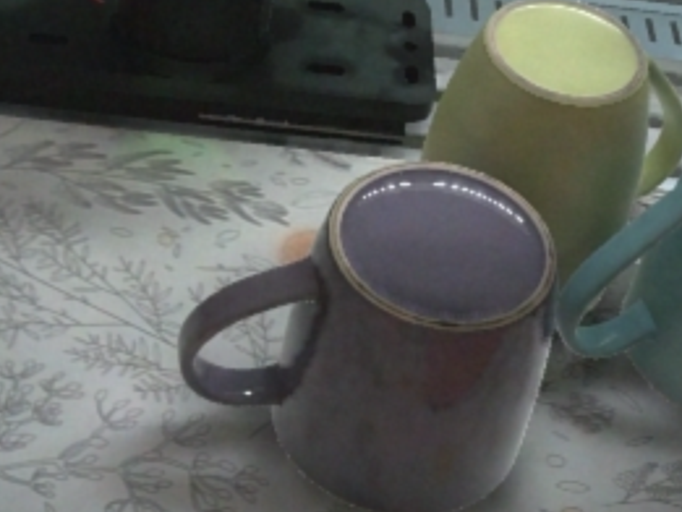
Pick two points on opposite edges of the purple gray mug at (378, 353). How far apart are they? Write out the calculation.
Real span: about 11.5 cm
Opposite edges: (294, 464), (506, 185)
Span in pixels = sqrt((506 - 294)^2 + (464 - 185)^2) = 350 px
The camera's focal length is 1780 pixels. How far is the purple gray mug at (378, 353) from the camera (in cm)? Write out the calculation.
Depth = focal length * real span / span in pixels = 1780 * 11.5 / 350 = 58.5 cm
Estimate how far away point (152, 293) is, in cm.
63.8
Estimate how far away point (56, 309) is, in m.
0.625
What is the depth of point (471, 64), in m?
0.621
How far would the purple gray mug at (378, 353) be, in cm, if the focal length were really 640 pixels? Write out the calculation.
Depth = focal length * real span / span in pixels = 640 * 11.5 / 350 = 21.0 cm
